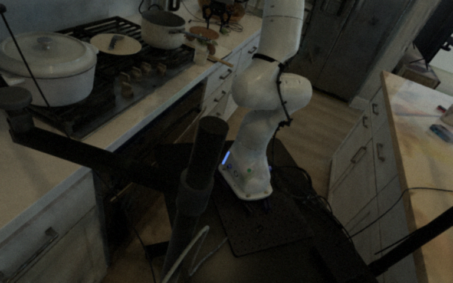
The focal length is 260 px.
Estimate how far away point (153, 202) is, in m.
1.394
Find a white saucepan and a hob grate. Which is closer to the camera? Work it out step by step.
White saucepan: pixel (156, 31), depth ~ 113.4 cm
Hob grate: pixel (126, 22), depth ~ 135.6 cm
Comparison: 113.4 < 135.6
Answer: white saucepan
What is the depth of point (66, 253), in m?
0.855
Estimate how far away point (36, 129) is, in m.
0.369
